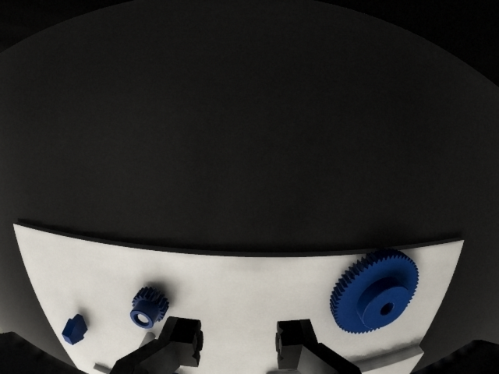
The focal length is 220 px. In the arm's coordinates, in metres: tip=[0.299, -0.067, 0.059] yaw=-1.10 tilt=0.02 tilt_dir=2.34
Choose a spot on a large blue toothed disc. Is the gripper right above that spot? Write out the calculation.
Large blue toothed disc: pixel (391, 291)
Going straight down, the gripper lands at: (242, 290)
Gap right in the image ≈ 0.084 m
Gap up in the image ≈ 0.007 m
Image right, in the arm's axes = (cos(yaw), sin(yaw)) = (cos(-1.10), sin(-1.10)) = (0.454, -0.891)
Image up, in the arm's axes = (-sin(yaw), cos(yaw)) = (0.891, 0.454)
Move = gap right × image right + gap up × image up = 0.084 × (0.454, -0.891) + 0.007 × (0.891, 0.454) = (0.044, -0.072) m
Target = tip + move = (0.299, -0.067) + (0.044, -0.072) = (0.343, -0.139) m
Length of the move = √(0.044² + (-0.072)²) = 0.084 m
Lined up (within 0.02 m)? 0.084 ≥ 0.02, so no
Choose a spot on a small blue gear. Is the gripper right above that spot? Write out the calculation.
Small blue gear: pixel (148, 298)
Going straight down, the gripper lands at: (242, 290)
Gap right in the image ≈ -0.056 m
Gap up in the image ≈ -0.004 m
Image right, in the arm's axes = (cos(yaw), sin(yaw)) = (cos(-1.10), sin(-1.10)) = (0.454, -0.891)
Image up, in the arm's axes = (-sin(yaw), cos(yaw)) = (0.891, 0.454)
Move = gap right × image right + gap up × image up = -0.056 × (0.454, -0.891) + (-0.004) × (0.891, 0.454) = (-0.029, 0.048) m
Target = tip + move = (0.299, -0.067) + (-0.029, 0.048) = (0.270, -0.019) m
Length of the move = √((-0.029)² + 0.048²) = 0.056 m
Lined up (within 0.02 m)? 0.056 ≥ 0.02, so no
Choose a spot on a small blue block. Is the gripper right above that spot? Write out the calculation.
Small blue block: pixel (72, 333)
Going straight down, the gripper lands at: (242, 290)
Gap right in the image ≈ -0.139 m
Gap up in the image ≈ -0.056 m
Image right, in the arm's axes = (cos(yaw), sin(yaw)) = (cos(-1.10), sin(-1.10)) = (0.454, -0.891)
Image up, in the arm's axes = (-sin(yaw), cos(yaw)) = (0.891, 0.454)
Move = gap right × image right + gap up × image up = -0.139 × (0.454, -0.891) + (-0.056) × (0.891, 0.454) = (-0.113, 0.098) m
Target = tip + move = (0.299, -0.067) + (-0.113, 0.098) = (0.186, 0.031) m
Length of the move = √((-0.113)² + 0.098²) = 0.150 m
Lined up (within 0.02 m)? 0.150 ≥ 0.02, so no
